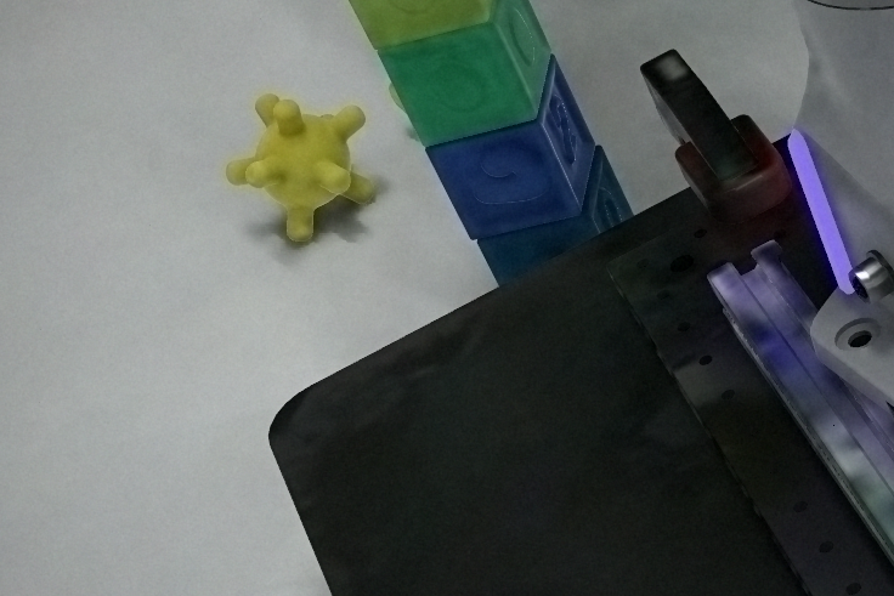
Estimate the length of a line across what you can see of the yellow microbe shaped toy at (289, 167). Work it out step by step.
Physical span ≈ 6.8 cm
Edge pixels: (232, 160), (368, 178)
Span in the image = √((368 − 232)² + (178 − 160)²) = 137 px
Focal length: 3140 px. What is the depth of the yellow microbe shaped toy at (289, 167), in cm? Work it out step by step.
Distance = focal length × physical span / span in the image = 3140 × 6.8 / 137 = 155.9 cm
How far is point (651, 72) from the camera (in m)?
1.267
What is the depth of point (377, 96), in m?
1.649
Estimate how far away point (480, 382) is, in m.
1.229
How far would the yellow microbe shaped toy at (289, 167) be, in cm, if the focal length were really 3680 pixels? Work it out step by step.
Distance = focal length × physical span / span in the image = 3680 × 6.8 / 137 = 182.7 cm
